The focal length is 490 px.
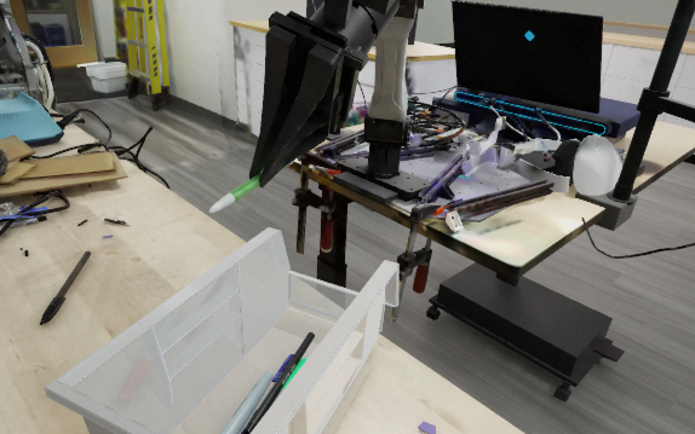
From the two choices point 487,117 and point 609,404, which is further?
point 609,404

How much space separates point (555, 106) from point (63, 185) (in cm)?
111.8

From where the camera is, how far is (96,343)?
1.649 ft

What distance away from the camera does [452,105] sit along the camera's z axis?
55.22 inches

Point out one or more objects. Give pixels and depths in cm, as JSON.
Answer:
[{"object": "green pen", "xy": [250, 185], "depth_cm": 39.0}, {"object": "small cardboard rectangle", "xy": [24, 167], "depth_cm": 80.5}]

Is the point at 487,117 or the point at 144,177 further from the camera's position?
the point at 487,117

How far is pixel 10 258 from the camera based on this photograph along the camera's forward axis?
633 mm

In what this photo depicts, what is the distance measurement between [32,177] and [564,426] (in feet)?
5.508

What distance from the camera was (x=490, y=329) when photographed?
1.897m

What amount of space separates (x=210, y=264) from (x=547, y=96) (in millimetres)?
941

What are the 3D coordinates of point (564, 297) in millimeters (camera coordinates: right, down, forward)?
(885, 330, 1992)

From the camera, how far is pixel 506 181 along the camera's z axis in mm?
1042

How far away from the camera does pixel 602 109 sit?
1.253m

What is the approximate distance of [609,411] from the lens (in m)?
1.695

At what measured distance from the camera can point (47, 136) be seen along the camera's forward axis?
1009 mm

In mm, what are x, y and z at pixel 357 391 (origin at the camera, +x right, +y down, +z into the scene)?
(10, 170, 471)

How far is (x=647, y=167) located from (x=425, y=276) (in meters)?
0.672

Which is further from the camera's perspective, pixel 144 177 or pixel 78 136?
pixel 78 136
